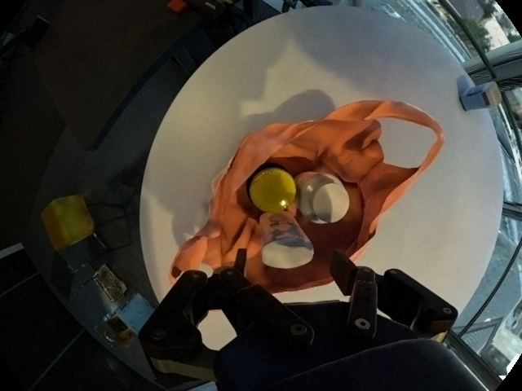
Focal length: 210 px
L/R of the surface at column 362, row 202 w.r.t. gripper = right
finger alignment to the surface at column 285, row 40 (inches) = right by 1; up by 11
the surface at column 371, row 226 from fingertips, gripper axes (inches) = right by 3; up by 1; forward by 1
